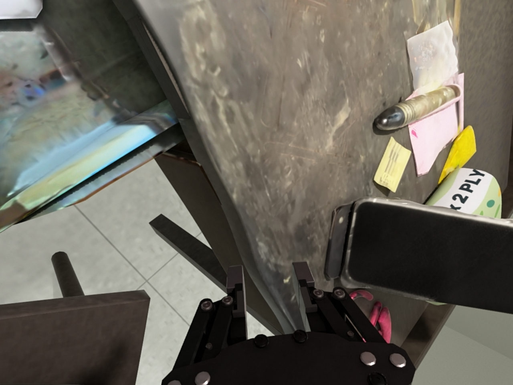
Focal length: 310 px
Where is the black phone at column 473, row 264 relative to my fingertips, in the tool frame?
18.0 cm to the right, then 4.7 cm down, then 5.7 cm forward
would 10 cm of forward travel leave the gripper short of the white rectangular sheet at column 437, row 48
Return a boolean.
True
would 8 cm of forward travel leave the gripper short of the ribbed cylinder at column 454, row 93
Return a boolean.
True
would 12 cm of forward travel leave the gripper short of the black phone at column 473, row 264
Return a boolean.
False
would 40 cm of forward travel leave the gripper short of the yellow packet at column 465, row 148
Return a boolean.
False
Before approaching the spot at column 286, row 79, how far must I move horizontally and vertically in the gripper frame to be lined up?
1.9 cm to the right, then 9.9 cm up
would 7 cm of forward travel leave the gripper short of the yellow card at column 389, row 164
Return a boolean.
True
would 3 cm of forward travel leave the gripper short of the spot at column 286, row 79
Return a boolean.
True
